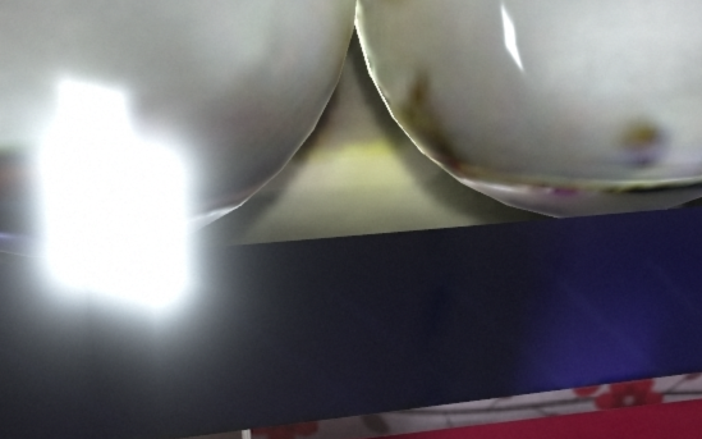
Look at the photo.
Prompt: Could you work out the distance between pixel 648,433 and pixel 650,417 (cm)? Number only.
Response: 0.6

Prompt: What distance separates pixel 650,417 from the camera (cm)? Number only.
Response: 14.9

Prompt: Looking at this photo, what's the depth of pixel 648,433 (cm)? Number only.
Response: 14.4

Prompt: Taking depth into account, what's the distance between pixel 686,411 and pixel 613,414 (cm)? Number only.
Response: 1.5

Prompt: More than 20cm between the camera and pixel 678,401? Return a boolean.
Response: false

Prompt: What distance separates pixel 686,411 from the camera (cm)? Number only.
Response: 15.1

